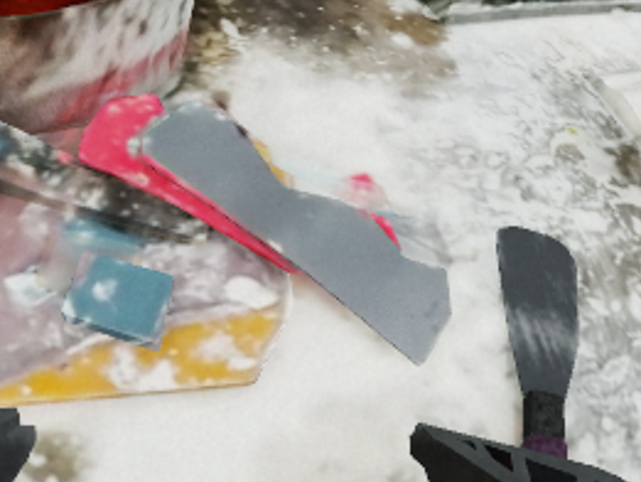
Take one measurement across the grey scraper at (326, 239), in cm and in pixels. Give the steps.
Real size ≈ 15.7 cm
Endpoints: (164, 118), (446, 329)
Size in the image = √((446 − 164)² + (329 − 118)²) = 352 px
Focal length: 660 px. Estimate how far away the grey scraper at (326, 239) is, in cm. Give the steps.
Distance = focal length × real size / size in the image = 660 × 15.7 / 352 = 29.4 cm
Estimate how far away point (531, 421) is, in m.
0.242
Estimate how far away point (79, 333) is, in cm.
25.1
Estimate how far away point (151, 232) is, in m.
0.278
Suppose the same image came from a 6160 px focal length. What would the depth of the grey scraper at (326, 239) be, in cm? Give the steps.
Distance = focal length × real size / size in the image = 6160 × 15.7 / 352 = 274.8 cm
